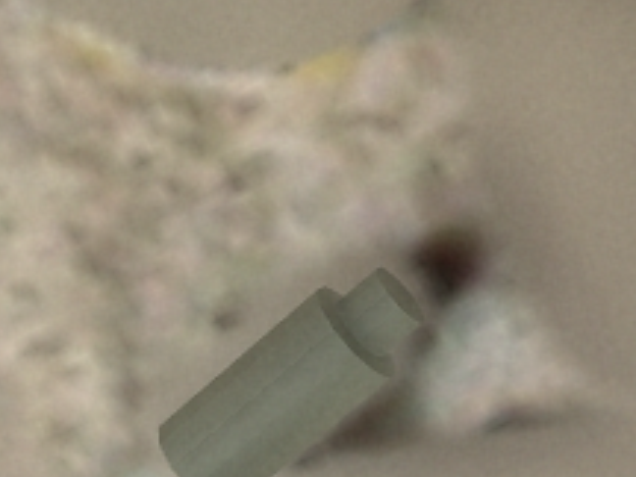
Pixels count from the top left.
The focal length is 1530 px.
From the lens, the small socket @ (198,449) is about 34 centimeters away.
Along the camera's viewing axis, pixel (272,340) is 34 centimeters out.
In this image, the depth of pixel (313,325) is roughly 33 centimeters.
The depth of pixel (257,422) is 33 centimeters.
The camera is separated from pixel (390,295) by 33 centimeters.
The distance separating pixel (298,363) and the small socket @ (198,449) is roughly 3 centimeters.
